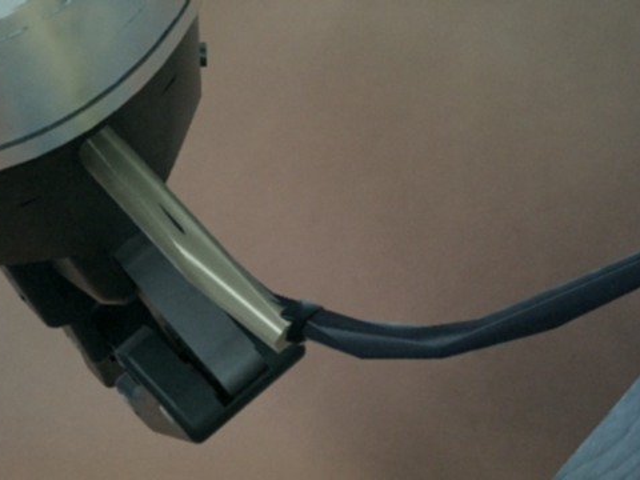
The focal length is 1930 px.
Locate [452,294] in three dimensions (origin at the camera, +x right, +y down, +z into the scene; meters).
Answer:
(0.048, 0.020, 0.706)

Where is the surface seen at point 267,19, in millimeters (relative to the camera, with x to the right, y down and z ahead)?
(-21, -88, 775)

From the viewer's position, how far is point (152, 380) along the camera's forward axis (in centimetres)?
34.6

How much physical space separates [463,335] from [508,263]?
0.440 m

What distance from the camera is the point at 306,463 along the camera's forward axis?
689 mm

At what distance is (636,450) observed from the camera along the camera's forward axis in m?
0.571

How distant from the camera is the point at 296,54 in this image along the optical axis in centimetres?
76.5

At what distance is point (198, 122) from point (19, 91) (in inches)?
20.46

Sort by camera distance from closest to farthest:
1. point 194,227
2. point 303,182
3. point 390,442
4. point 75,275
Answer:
point 194,227 < point 75,275 < point 390,442 < point 303,182

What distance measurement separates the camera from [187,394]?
13.56 inches

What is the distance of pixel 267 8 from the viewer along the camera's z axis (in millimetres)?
777

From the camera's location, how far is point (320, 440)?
692 mm

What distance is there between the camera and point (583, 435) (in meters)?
0.673

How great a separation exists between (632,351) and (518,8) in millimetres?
151

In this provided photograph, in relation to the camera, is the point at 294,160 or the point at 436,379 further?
the point at 294,160

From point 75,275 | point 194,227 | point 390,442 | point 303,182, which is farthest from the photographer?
point 303,182

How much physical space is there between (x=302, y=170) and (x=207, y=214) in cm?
4.0

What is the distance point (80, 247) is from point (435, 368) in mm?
381

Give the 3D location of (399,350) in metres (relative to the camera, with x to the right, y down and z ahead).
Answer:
(0.011, 0.015, 0.272)

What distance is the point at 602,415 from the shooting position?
674mm

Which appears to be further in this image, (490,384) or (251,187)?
(251,187)

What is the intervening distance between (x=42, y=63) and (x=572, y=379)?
1.530 ft

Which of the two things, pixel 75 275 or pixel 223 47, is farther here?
pixel 223 47
